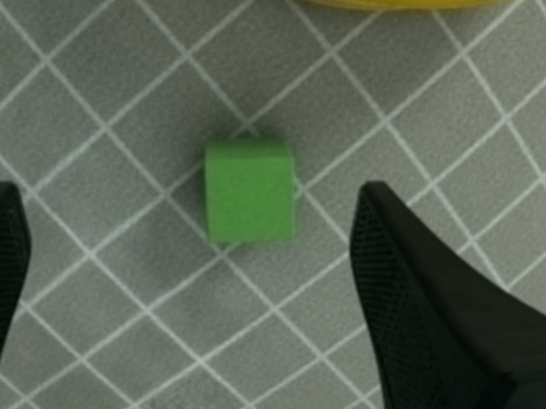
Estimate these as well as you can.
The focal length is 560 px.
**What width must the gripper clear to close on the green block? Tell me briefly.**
My estimate is 3.4 cm.

